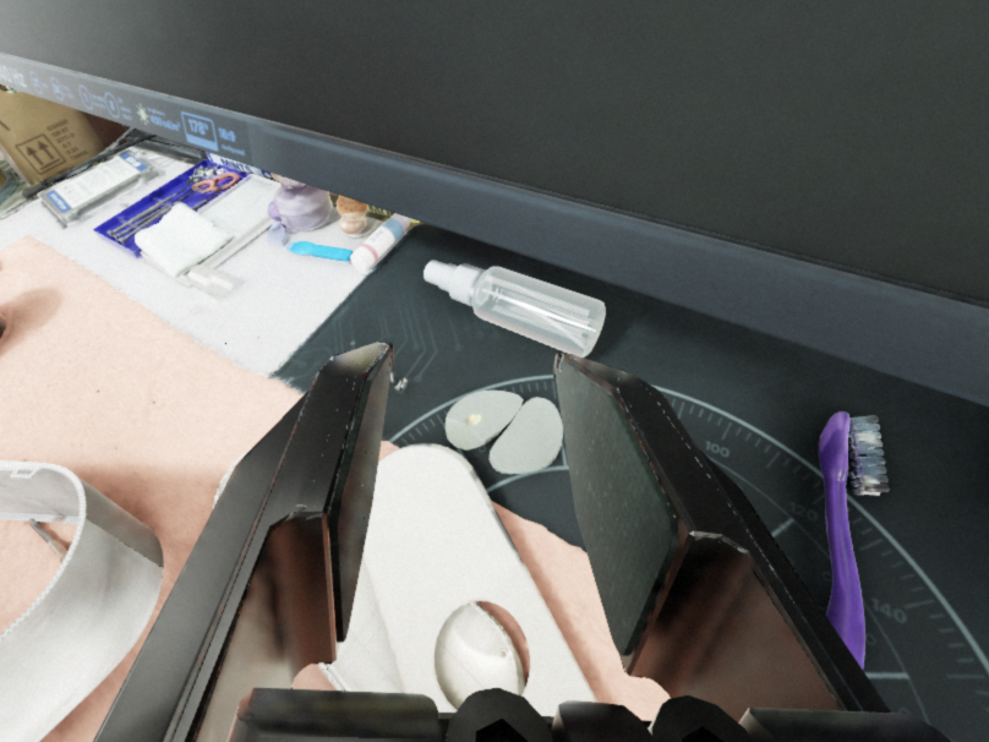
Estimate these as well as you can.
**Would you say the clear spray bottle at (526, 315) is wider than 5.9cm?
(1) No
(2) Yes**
1

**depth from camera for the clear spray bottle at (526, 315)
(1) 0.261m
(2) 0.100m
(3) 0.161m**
1

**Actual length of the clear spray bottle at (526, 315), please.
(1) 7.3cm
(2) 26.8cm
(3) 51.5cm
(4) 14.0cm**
1

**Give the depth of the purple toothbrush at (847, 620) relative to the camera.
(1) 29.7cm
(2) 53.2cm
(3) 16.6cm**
3

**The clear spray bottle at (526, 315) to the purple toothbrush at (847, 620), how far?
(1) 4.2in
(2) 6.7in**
2

